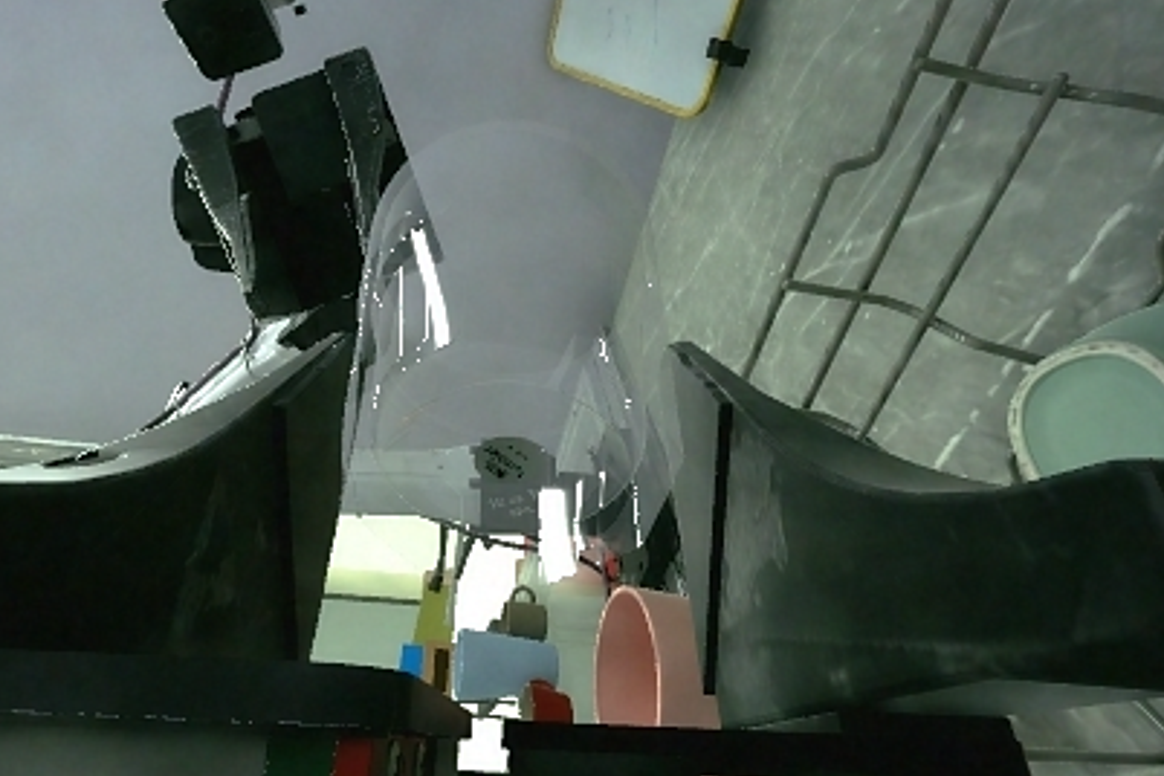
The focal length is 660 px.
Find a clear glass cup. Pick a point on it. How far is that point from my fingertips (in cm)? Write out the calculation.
Where the fingertips would meet: at (510, 329), depth ≈ 14.6 cm
Clear glass cup: at (461, 412), depth ≈ 12.1 cm
Forward = object depth − fingertip depth = 12.1 − 14.6 = -2.5 cm
Right of the fingertips ≈ -0.9 cm
Down from the fingertips ≈ 1.8 cm
Distance = √(forward² + right² + down²) = √((-2.5)² + (-0.9)² + 1.8²) = 3.2 cm
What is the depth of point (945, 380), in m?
0.304
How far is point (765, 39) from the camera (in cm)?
51.6
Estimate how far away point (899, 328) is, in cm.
33.7
